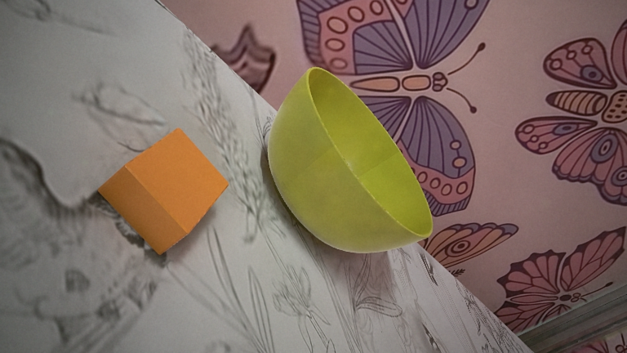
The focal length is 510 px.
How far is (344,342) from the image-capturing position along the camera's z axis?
246 mm

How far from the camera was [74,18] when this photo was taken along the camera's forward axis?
0.729ft

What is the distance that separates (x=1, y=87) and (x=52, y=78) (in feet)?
0.08

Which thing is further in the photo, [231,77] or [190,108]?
[231,77]

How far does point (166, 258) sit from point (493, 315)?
40.0cm

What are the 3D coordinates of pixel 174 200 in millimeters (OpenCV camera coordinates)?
(-48, 8, 177)

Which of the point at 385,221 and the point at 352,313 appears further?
the point at 352,313

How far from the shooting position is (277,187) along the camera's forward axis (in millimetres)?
277

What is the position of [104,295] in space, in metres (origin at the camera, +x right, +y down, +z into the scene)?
(-0.062, 0.036, 0.152)

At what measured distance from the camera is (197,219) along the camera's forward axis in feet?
0.59

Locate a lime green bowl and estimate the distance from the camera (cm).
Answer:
(349, 163), 33.6 cm

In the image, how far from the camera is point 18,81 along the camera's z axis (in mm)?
174

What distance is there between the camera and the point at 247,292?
20.8cm

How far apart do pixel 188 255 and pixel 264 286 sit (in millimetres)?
41

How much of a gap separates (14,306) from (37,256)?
0.02 m

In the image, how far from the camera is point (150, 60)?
0.830ft

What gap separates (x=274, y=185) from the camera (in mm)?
279

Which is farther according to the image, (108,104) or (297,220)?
(297,220)
